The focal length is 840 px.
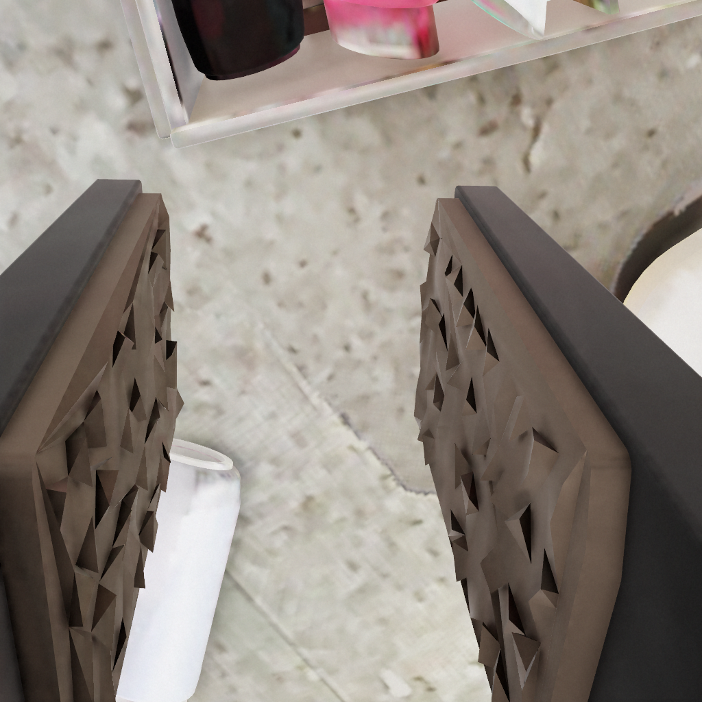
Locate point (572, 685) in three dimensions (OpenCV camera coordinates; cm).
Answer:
(1.2, 1.8, 4.4)

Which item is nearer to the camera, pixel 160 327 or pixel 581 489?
pixel 581 489

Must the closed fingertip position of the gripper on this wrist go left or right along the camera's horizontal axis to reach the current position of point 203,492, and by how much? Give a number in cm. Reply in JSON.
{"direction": "left", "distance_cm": 2.1}

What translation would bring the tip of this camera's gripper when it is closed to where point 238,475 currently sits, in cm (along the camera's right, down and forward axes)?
(-1.6, 2.7, 7.4)

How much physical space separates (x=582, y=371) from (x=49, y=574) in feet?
0.096

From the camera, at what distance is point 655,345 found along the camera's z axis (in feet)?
0.159

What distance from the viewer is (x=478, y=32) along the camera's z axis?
0.107 m

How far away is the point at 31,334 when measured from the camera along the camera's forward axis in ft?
0.154

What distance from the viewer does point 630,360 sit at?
4.7 cm

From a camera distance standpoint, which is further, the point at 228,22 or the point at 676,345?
the point at 676,345

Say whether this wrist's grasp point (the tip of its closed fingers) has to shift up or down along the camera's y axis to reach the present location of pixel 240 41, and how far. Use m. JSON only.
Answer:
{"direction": "up", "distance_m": 0.033}

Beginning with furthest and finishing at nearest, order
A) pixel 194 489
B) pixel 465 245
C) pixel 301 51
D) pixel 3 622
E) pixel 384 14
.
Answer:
1. pixel 194 489
2. pixel 301 51
3. pixel 384 14
4. pixel 465 245
5. pixel 3 622

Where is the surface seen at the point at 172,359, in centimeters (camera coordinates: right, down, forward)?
(-1.6, 0.1, 7.8)

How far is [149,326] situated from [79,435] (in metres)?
0.025

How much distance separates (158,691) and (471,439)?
130 millimetres

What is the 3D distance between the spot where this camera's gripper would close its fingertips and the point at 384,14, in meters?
0.038

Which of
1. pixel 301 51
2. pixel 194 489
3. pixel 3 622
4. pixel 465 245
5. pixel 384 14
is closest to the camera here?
pixel 3 622

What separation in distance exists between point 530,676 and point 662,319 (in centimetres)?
10.6

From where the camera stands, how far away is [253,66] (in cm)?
10.2

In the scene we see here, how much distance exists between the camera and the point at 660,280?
148mm

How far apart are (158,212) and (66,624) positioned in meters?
0.041

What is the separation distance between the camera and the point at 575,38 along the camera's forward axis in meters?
0.098

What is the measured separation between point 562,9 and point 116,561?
8.9 centimetres

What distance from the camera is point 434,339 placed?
0.077 m

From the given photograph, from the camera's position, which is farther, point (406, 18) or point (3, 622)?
point (406, 18)

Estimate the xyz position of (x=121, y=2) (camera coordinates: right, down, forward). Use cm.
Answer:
(-2.6, -4.0, 9.6)

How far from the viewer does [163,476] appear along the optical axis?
7.2 centimetres
